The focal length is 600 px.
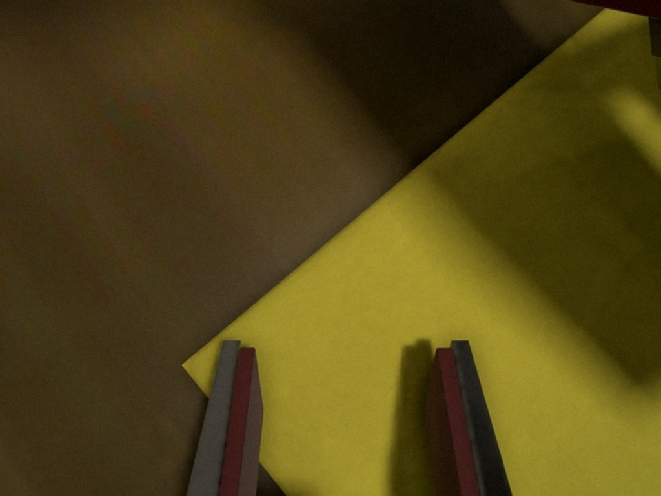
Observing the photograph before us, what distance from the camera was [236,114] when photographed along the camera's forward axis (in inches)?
6.22

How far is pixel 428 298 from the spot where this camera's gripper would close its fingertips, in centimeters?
3.1

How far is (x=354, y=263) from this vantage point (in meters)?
0.146

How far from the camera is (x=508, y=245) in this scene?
0.482 feet

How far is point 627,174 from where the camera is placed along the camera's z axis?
0.492 feet

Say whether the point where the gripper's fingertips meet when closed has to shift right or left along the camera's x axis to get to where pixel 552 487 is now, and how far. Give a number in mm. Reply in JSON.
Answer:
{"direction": "right", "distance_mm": 48}

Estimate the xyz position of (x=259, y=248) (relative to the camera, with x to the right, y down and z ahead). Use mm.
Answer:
(-18, 0, 152)

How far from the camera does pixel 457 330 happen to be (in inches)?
5.64

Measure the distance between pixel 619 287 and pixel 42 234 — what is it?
0.144 meters

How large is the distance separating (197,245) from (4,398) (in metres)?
0.059

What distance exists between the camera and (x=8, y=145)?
0.156 m

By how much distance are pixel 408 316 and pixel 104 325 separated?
0.075 meters

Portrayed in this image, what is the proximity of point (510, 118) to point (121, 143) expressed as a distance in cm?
10.0

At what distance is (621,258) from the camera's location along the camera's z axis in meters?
0.146

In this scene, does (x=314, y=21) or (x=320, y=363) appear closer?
(x=320, y=363)

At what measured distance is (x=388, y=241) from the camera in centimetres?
14.7

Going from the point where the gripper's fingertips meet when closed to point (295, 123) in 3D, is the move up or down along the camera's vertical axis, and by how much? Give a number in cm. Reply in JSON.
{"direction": "up", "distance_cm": 6.1}

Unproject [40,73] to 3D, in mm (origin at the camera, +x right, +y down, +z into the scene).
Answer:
(-77, -46, 160)

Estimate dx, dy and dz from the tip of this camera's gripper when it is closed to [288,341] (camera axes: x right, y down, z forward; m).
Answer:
(-0.013, -0.006, 0.015)

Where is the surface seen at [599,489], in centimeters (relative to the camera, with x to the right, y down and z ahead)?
(6.2, 5.5, 13.8)

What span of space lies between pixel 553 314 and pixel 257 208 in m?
0.077

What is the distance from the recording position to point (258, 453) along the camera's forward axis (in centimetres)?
12.6
